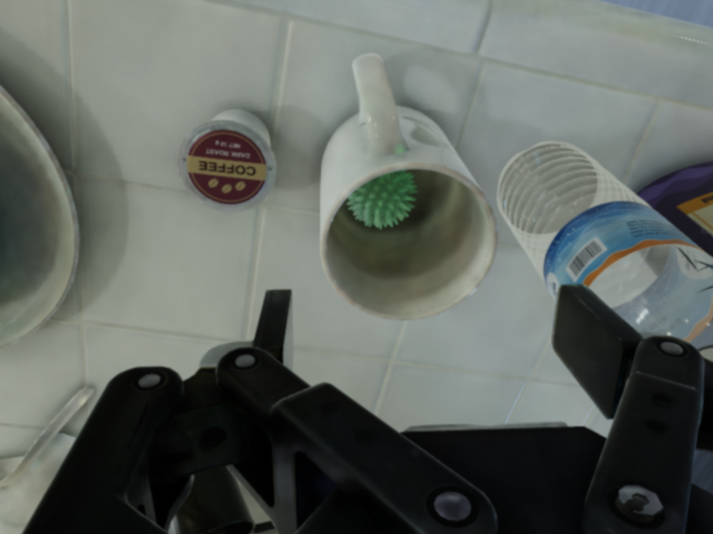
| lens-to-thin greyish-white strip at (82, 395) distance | 415 mm |
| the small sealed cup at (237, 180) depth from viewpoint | 291 mm |
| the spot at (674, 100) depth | 329 mm |
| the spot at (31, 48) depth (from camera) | 297 mm |
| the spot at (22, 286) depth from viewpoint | 359 mm |
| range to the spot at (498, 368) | 431 mm |
